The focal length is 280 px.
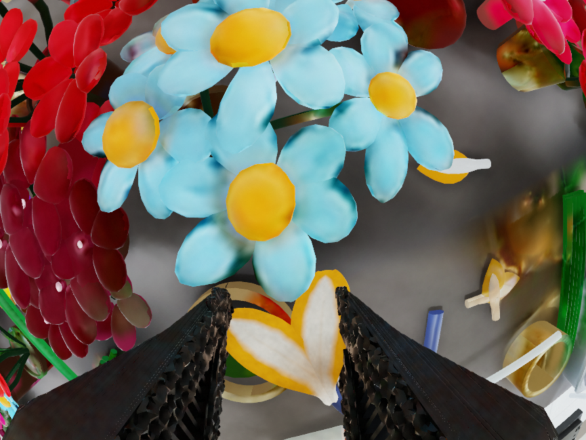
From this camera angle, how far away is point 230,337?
89 mm

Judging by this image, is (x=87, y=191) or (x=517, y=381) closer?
(x=87, y=191)

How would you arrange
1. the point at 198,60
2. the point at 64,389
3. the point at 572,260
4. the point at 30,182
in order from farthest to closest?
the point at 572,260, the point at 30,182, the point at 198,60, the point at 64,389

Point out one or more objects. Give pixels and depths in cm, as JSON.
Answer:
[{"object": "red flower bouquet", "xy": [90, 19], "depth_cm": 5.4}, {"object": "blue daisy bouquet", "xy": [220, 164], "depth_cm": 6.0}, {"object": "green stems", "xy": [572, 268], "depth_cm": 15.2}]

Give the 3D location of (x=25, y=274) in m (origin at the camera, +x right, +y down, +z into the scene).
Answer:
(-0.107, 0.024, 0.075)

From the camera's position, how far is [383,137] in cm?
7.1

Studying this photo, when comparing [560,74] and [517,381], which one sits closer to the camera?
[560,74]

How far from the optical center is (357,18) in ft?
0.265

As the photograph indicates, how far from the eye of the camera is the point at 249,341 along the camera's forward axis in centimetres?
8.8

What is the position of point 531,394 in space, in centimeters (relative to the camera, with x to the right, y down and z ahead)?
(20.6, 15.4, 14.9)

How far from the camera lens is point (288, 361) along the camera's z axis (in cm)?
8.3

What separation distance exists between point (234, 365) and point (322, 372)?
0.105m

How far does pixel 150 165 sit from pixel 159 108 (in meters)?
0.014

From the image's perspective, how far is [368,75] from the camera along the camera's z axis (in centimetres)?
6.9

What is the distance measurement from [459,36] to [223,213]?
158 mm

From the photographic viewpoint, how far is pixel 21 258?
0.072 metres

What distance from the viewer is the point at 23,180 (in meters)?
0.073

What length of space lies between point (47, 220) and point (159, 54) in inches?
2.73
